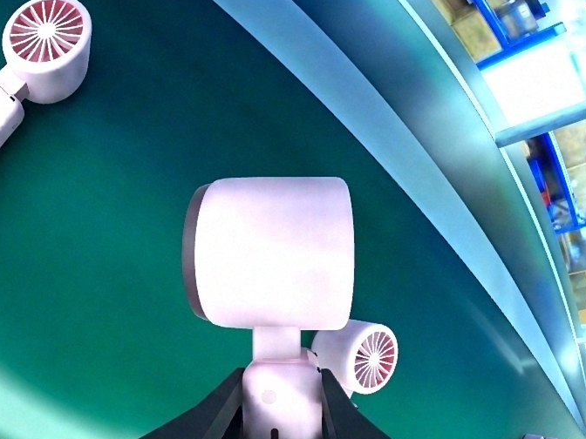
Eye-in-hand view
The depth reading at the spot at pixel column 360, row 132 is 40 cm.
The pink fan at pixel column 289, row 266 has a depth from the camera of 10 cm.
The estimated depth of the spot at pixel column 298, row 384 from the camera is 10 cm.
